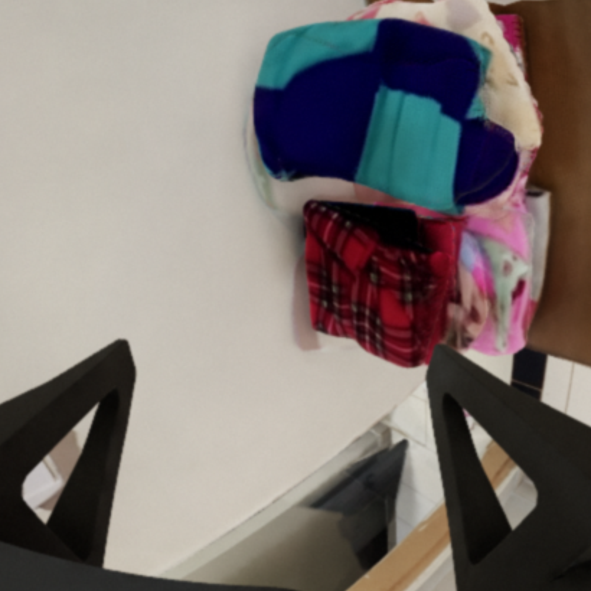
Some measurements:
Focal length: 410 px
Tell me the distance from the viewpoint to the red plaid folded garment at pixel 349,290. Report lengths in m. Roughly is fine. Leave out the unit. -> 0.37
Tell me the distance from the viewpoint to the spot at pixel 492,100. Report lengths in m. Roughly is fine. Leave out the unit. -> 0.24
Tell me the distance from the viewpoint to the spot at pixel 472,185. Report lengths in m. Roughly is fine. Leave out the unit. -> 0.26
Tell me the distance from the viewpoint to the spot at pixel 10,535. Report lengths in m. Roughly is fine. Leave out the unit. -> 0.05
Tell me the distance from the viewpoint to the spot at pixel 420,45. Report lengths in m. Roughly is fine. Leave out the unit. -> 0.22
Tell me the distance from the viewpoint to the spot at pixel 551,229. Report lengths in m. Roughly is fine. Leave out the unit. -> 0.36
